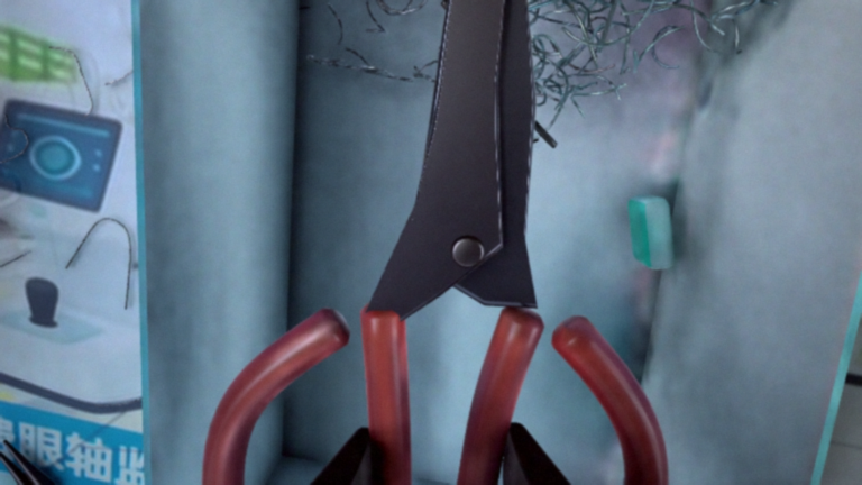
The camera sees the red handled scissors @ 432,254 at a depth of 9.3 cm.
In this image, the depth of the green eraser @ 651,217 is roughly 18.6 cm.
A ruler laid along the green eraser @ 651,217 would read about 2.7 cm.
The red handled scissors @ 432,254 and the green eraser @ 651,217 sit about 12.1 cm from each other.
